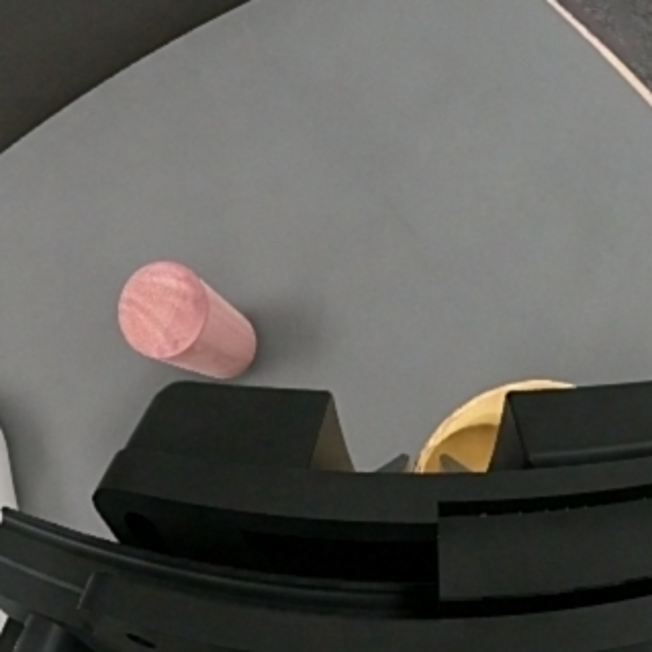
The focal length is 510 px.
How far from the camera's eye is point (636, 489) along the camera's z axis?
0.04 metres

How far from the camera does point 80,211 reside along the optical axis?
35.2cm

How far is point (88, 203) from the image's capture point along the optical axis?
0.35m

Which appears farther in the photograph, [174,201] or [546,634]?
[174,201]

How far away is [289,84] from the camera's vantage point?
1.175ft

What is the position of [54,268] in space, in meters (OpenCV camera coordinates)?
(-0.204, -0.032, 0.346)

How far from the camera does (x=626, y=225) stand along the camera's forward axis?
0.32 metres

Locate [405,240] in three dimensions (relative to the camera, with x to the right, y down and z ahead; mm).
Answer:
(52, -56, 329)

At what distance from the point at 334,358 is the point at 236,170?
14.8 centimetres

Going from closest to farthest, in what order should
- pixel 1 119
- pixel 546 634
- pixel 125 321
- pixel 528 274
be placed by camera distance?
pixel 546 634 → pixel 125 321 → pixel 528 274 → pixel 1 119

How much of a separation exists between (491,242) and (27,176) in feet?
1.20

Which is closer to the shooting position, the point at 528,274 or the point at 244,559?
the point at 244,559

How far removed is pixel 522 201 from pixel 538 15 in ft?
0.63

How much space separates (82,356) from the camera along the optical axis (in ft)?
1.09

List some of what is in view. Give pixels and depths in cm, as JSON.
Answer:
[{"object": "pink cylinder", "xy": [199, 338], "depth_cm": 22.3}]

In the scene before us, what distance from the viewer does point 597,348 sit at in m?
0.30

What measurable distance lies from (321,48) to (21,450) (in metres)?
0.38

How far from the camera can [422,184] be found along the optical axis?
0.34 meters
